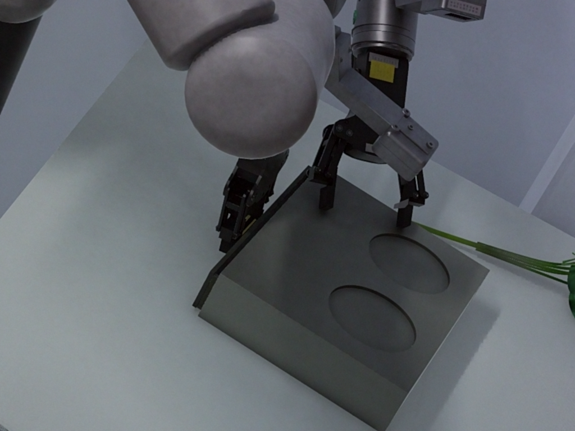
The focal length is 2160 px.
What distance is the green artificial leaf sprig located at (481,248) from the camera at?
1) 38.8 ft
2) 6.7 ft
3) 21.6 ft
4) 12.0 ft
2)

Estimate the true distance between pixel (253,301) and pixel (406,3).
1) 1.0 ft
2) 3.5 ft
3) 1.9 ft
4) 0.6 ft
1)

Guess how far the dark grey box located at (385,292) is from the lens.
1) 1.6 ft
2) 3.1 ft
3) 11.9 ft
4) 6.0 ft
4)

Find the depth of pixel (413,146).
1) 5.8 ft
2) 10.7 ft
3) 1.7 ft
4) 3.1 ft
1)

